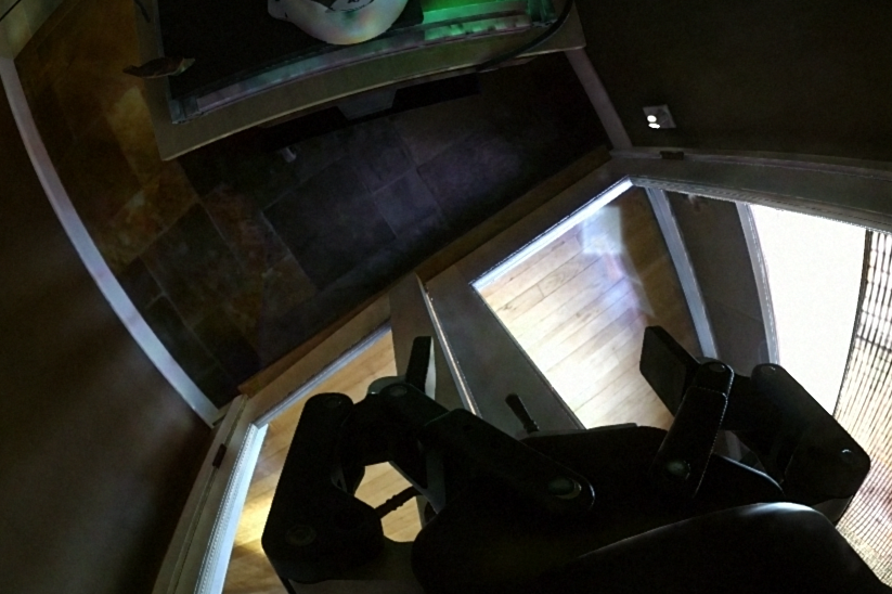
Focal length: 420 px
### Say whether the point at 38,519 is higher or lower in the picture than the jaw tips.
Lower

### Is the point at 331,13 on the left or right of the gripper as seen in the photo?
Left

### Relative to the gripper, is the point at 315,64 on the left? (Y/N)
Y

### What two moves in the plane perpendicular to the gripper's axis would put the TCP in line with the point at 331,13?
Left: 155 millimetres; up: 217 millimetres

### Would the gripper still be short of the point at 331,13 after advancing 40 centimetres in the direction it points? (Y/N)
N

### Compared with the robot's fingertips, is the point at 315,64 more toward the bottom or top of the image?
Top

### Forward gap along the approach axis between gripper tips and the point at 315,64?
Approximately 312 millimetres

